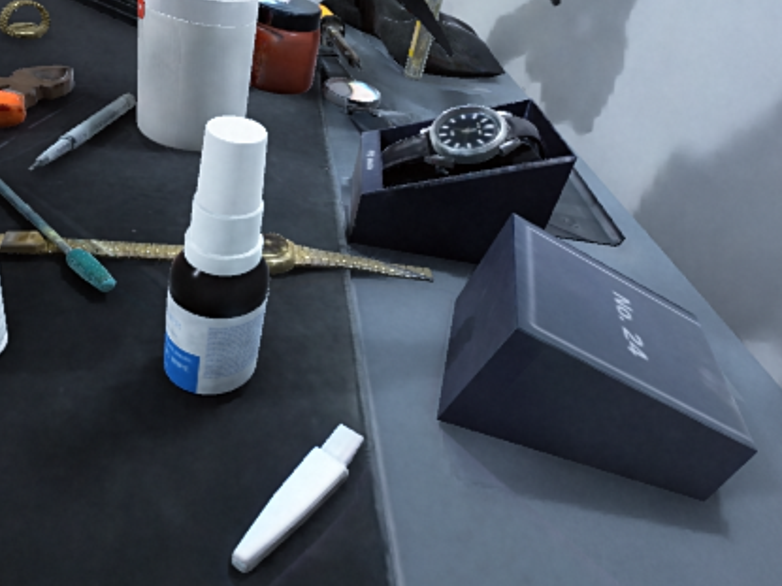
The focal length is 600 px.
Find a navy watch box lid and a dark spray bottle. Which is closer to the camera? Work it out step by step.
Navy watch box lid: at (551, 351), depth ≈ 21.9 cm
Dark spray bottle: at (215, 287), depth ≈ 19.7 cm
Compare the depths: 19.7 < 21.9
Closer to the camera: dark spray bottle
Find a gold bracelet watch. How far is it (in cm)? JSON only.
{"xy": [279, 251], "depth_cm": 29.2}
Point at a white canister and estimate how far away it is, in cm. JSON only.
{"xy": [178, 44], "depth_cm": 32.8}
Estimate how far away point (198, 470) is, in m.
0.200
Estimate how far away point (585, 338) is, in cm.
23.2
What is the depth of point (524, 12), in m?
0.692
